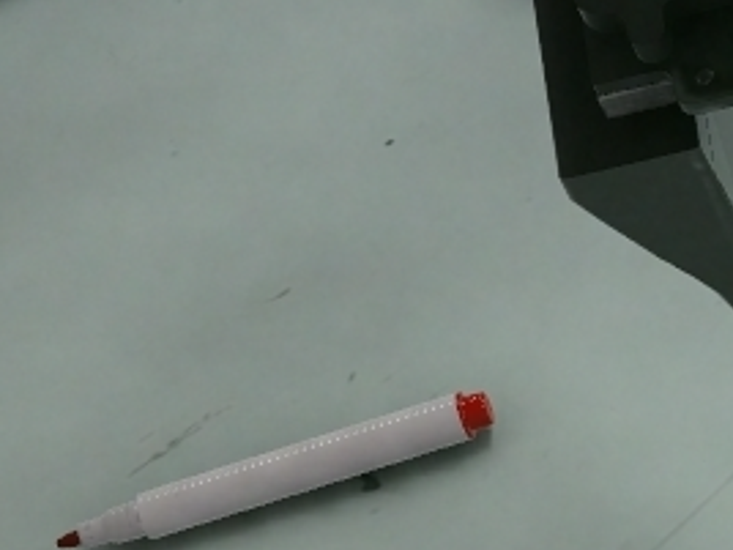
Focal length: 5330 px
the surface at column 179, row 329 distance from lens: 42.1 inches.
depth to the surface at column 726, row 368: 39.4 inches.
the surface at column 723, row 72 ↔ the surface at column 726, row 368 distance: 8.5 inches.
